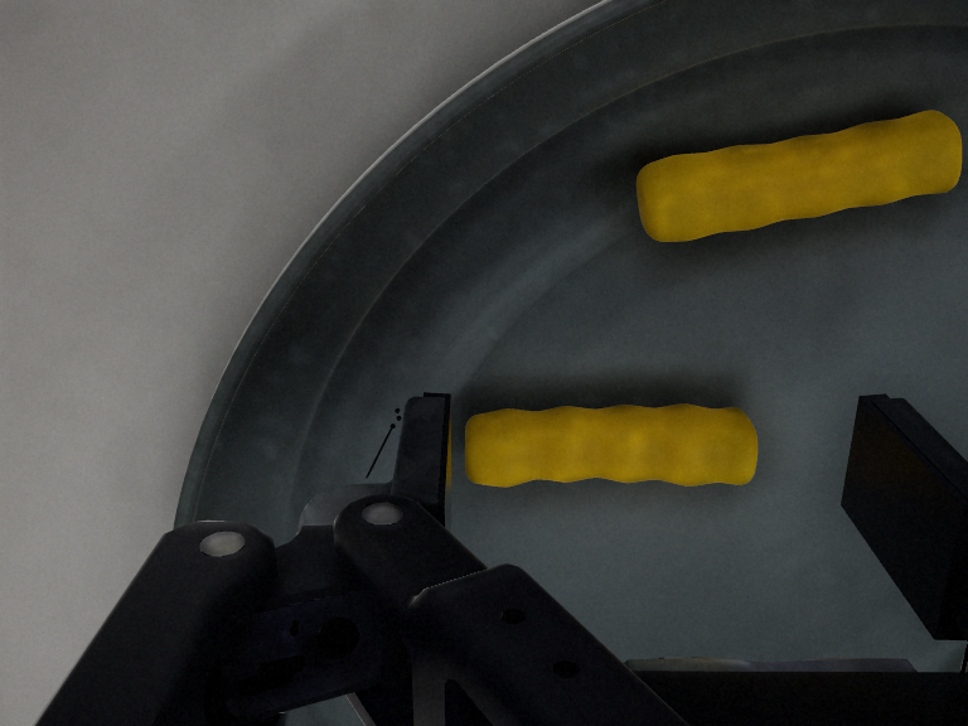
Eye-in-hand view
Operator: Is the tool tip closer to the yellow stick seen at [673, 434] or the point at [208, 44]?
Robot: yellow stick seen at [673, 434]
Operator: Along the gripper frame's vertical axis, how far is the point at [884, 308] from where the gripper points? (Unit: inches)
Robot: up by 0.6
Operator: What planar nudge makes the fingers point straight at the point at [924, 313]? (Unit: inches)
Robot: right by 2.1 and up by 0.6
Operator: From the tips of the fingers, how far forward along the approach axis is the point at [924, 313]? (Unit: inches)
Robot: 0.7
Operator: the depth at the point at [884, 308]? (Unit: inches)
Robot: 7.3
Operator: Is the gripper to the left of the point at [884, 308] in the image? (Y/N)
Robot: Y
